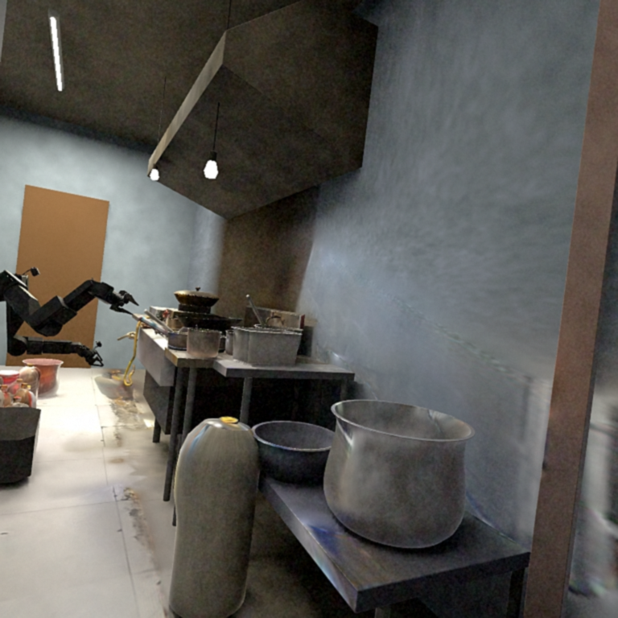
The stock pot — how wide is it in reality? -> 0.40 metres
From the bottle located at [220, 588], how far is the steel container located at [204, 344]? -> 0.95 metres
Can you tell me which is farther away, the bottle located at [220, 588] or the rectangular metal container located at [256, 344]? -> the rectangular metal container
